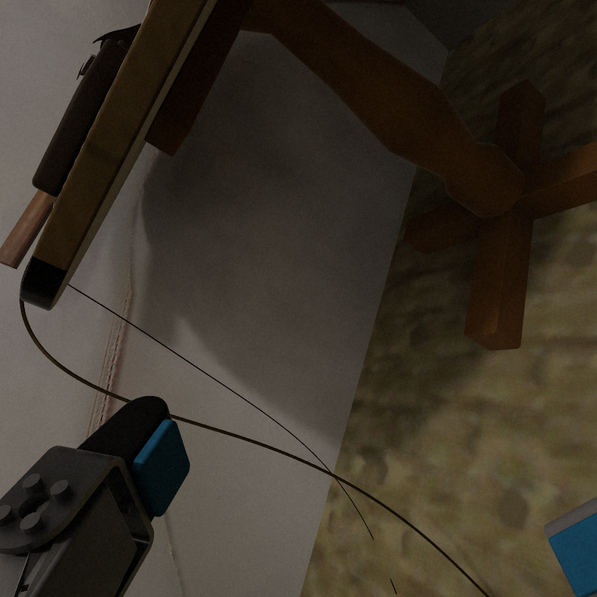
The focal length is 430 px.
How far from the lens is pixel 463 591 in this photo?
71.7cm

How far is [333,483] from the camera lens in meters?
1.079

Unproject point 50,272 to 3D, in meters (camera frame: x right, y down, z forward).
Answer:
(-0.202, -0.021, 0.344)

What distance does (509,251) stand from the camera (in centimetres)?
85.6

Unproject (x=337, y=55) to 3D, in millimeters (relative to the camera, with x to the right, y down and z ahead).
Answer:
(64, -396, 694)

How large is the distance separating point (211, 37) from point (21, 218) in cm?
37.7

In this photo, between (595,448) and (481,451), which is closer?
(595,448)

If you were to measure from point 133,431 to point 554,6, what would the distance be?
5.086 ft

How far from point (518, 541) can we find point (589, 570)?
2.202 feet

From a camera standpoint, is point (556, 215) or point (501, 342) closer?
point (501, 342)

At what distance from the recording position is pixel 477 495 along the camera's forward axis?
30.21 inches

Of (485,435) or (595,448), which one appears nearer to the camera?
(595,448)

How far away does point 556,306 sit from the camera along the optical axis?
0.800 m

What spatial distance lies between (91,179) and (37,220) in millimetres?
411

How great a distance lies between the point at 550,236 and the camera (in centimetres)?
87.6

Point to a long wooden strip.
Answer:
(7,253)

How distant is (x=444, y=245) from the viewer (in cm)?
110.7

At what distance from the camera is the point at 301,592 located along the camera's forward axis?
3.305 ft
